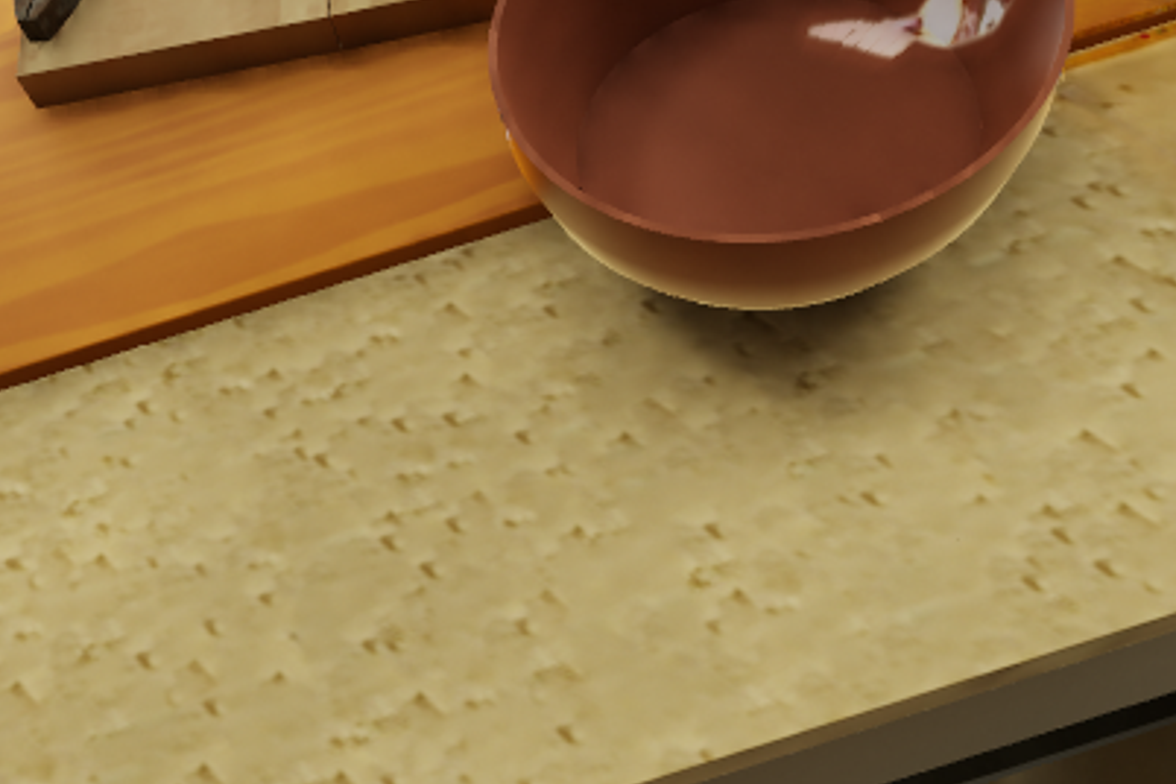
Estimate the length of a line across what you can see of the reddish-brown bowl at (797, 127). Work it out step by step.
True size ≈ 19.2 cm
Edges: (488, 71), (1061, 71)
Size in pixels = 1061 - 488 = 573 px
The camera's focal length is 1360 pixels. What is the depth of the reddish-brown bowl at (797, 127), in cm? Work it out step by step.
Depth = focal length × true size / size in pixels = 1360 × 19.2 / 573 = 45.6 cm
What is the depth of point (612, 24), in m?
0.52
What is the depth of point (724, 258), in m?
0.42
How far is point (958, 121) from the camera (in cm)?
48.8
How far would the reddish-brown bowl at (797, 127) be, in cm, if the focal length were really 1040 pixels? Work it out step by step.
Depth = focal length × true size / size in pixels = 1040 × 19.2 / 573 = 34.8 cm
